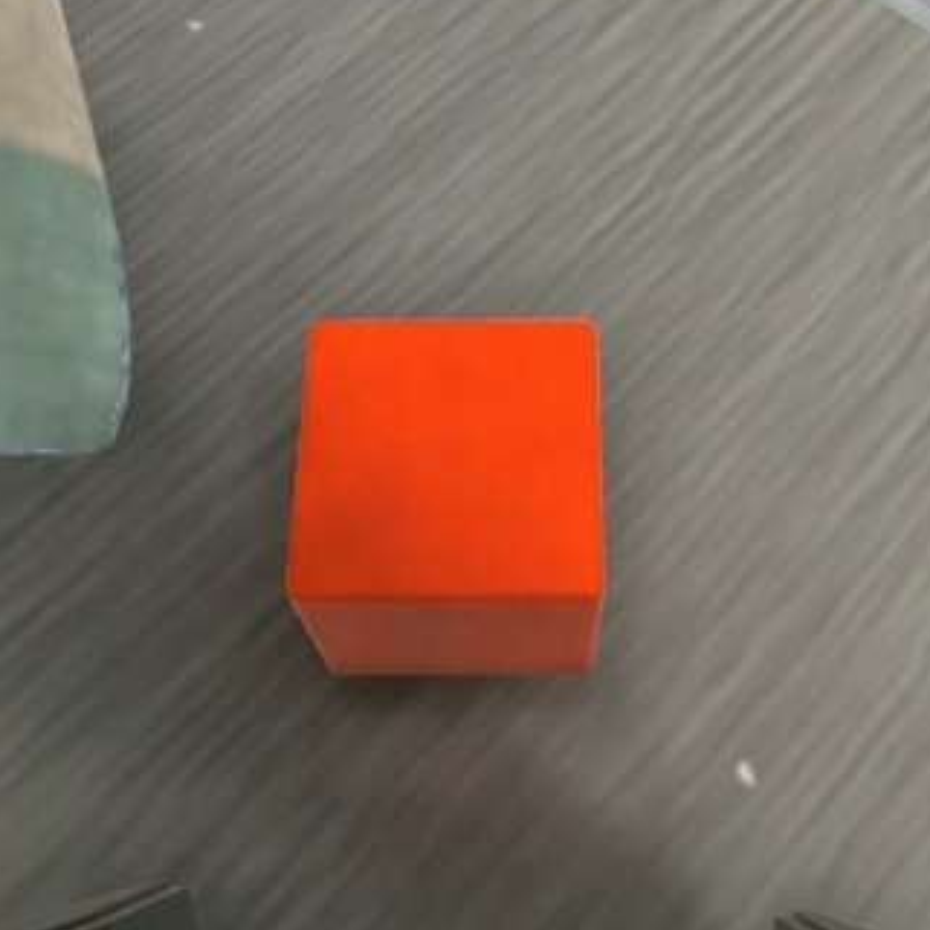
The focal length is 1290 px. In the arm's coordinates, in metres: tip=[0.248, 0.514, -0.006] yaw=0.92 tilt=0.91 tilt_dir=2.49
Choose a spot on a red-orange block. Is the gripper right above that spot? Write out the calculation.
Red-orange block: at (479, 421)
Where the gripper would land: (473, 923)
Gap right in the image ~ 0.001 m
Gap up in the image ~ 0.037 m
Image right, in the arm's axes = (cos(yaw), sin(yaw)) = (cos(0.92), sin(0.92)) = (0.606, 0.796)
Image up, in the arm's axes = (-sin(yaw), cos(yaw)) = (-0.796, 0.606)
Move = gap right * image right + gap up * image up = 0.001 * (0.606, 0.796) + 0.037 * (-0.796, 0.606) = (-0.029, 0.023) m
Target = tip + move = (0.248, 0.514) + (-0.029, 0.023) = (0.219, 0.537) m
Length of the move = sqrt((-0.029)**2 + 0.023**2) = 0.037 m
Lined up (within 0.02 m)? 0.037 >= 0.02, so no
